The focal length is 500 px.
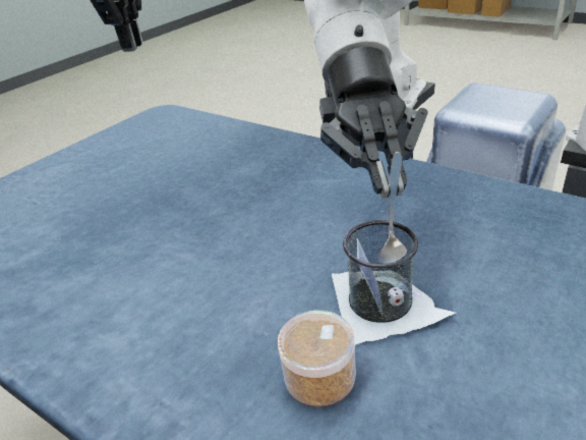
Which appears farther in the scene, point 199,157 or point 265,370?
point 199,157

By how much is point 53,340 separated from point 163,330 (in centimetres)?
14.1

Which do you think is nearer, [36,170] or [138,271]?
[138,271]

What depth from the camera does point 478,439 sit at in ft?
1.601

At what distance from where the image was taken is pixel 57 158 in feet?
3.579

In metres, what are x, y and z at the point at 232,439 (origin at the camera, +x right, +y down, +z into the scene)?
(-0.061, 0.224, 0.519)

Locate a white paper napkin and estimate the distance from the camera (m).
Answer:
(419, 312), 0.623 m

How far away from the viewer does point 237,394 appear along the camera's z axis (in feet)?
1.843

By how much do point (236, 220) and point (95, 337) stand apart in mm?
283

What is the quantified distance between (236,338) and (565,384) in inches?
14.76

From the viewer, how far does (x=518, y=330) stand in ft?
1.935

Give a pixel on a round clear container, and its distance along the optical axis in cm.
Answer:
[312,391], 52.0 cm

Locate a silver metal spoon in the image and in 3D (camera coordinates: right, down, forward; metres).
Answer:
[388, 253], at (0.113, 0.039, 0.592)

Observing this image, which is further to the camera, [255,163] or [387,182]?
[255,163]

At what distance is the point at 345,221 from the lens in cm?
80.3

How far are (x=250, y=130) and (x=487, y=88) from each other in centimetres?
53.3

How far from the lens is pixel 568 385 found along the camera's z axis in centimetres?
52.4

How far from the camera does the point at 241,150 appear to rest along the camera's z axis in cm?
103.9

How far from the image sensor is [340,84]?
58.2cm

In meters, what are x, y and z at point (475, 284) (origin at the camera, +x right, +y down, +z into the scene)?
(0.242, 0.085, 0.659)
